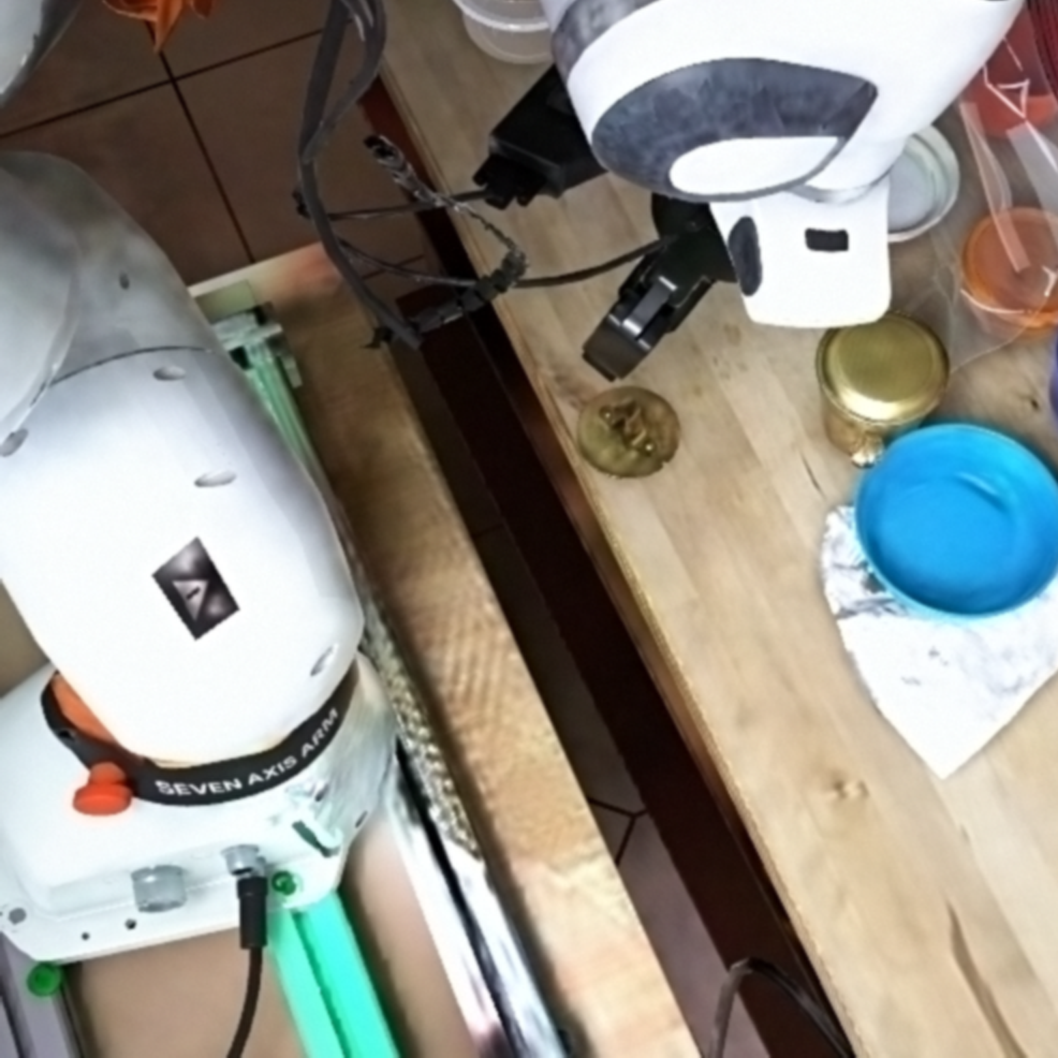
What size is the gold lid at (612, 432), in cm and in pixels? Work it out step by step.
Actual span ≈ 5.9 cm
Edges: (576, 432), (679, 432)
Span in the image = 679 − 576 = 103 px
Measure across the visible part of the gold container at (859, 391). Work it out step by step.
Actual span ≈ 8.4 cm
Edges: (822, 429), (927, 324)
Span in the image = √((927 − 822)² + (429 − 324)²) = 148 px
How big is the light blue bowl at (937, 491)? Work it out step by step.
Actual span ≈ 11.1 cm
Edges: (916, 430), (1006, 612)
Span in the image = √((1006 − 916)² + (612 − 430)²) = 203 px
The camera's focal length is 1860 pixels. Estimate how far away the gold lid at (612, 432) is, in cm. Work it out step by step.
Depth = focal length × actual span / span in the image = 1860 × 5.9 / 103 = 106.5 cm
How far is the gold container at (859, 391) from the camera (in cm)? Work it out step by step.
Depth = focal length × actual span / span in the image = 1860 × 8.4 / 148 = 105.6 cm
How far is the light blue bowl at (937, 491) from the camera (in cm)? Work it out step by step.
Depth = focal length × actual span / span in the image = 1860 × 11.1 / 203 = 101.7 cm
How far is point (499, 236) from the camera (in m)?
0.61
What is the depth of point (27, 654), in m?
1.03
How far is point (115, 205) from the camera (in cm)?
70.6
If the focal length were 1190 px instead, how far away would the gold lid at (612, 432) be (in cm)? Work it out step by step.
Depth = focal length × actual span / span in the image = 1190 × 5.9 / 103 = 68.2 cm
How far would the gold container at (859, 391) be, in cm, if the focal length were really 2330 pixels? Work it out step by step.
Depth = focal length × actual span / span in the image = 2330 × 8.4 / 148 = 132.2 cm
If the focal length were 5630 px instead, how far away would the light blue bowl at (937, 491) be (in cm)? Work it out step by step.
Depth = focal length × actual span / span in the image = 5630 × 11.1 / 203 = 307.8 cm
